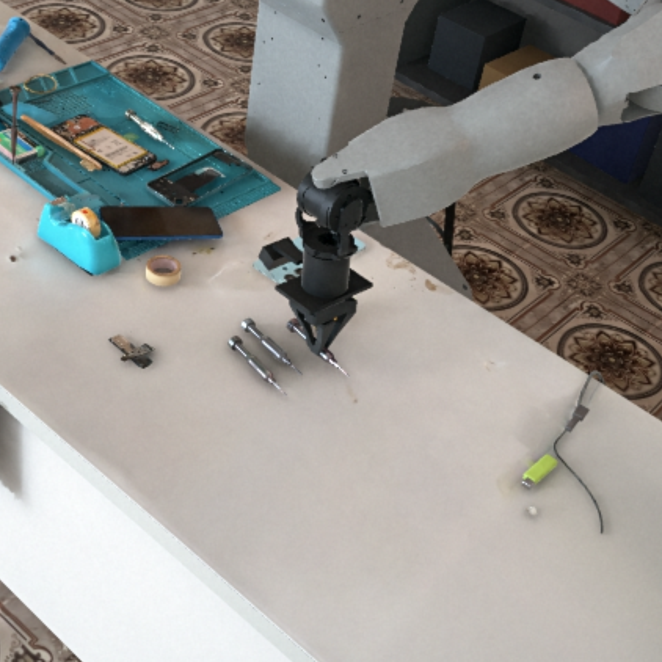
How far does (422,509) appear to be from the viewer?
131.5 centimetres

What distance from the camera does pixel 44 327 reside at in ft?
4.770

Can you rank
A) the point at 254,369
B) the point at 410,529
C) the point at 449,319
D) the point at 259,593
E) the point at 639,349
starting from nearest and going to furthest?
the point at 259,593, the point at 410,529, the point at 254,369, the point at 449,319, the point at 639,349

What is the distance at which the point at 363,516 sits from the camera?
129.3 cm

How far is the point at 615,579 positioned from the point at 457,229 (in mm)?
1894

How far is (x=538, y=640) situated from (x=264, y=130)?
1.050m

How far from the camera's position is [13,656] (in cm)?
194.6

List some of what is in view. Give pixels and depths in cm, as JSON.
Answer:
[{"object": "teal repair mat", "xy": [99, 185], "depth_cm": 169.7}, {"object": "black phone", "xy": [137, 228], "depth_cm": 160.1}, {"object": "teal tape dispenser", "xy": [61, 225], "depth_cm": 154.8}, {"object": "opened smartphone", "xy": [72, 129], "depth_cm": 178.4}]

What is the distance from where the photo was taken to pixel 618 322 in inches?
113.52

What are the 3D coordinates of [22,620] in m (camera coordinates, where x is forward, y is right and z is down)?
(2.001, -0.531, 0.499)

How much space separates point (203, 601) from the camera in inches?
50.09

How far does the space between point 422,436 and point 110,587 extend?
0.425 meters

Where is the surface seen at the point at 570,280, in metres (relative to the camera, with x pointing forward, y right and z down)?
(2.990, 0.622, -0.132)

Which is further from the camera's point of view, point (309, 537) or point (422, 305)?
point (422, 305)

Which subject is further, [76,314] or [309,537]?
[76,314]

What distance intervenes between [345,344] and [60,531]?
1.415ft

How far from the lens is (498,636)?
119.7 cm

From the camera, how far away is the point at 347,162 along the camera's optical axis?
4.274 feet
